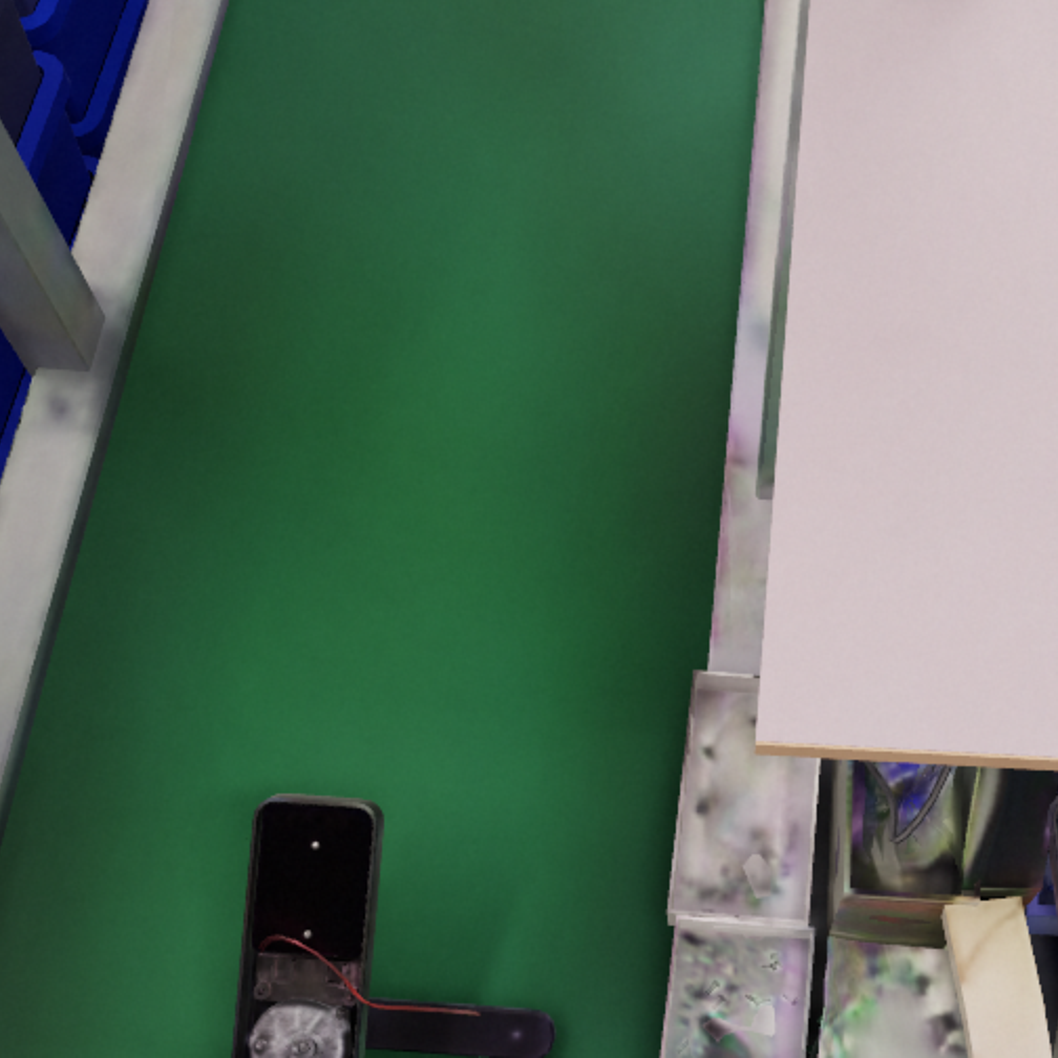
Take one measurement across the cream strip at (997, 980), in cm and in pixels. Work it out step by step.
Physical size ~ 4.2 cm
Edge pixels: (955, 989), (1036, 973)
Size in pixels = sqrt((1036 - 955)**2 + (989 - 973)**2) = 83 px
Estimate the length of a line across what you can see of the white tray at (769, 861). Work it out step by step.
Physical size ~ 13.4 cm
Edge pixels: (737, 921), (755, 676)
Size in pixels = sqrt((755 - 737)**2 + (921 - 676)**2) = 246 px
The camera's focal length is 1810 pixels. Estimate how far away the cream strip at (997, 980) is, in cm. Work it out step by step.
Depth = focal length * physical size / size in pixels = 1810 * 4.2 / 83 = 91.6 cm
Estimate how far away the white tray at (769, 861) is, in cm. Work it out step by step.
Depth = focal length * physical size / size in pixels = 1810 * 13.4 / 246 = 98.6 cm
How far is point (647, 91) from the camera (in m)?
1.257
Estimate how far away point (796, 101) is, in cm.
76.3
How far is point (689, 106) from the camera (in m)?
1.253
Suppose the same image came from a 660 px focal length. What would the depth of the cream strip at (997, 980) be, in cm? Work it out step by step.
Depth = focal length * physical size / size in pixels = 660 * 4.2 / 83 = 33.4 cm
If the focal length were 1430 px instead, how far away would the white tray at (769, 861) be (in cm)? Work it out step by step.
Depth = focal length * physical size / size in pixels = 1430 * 13.4 / 246 = 77.9 cm
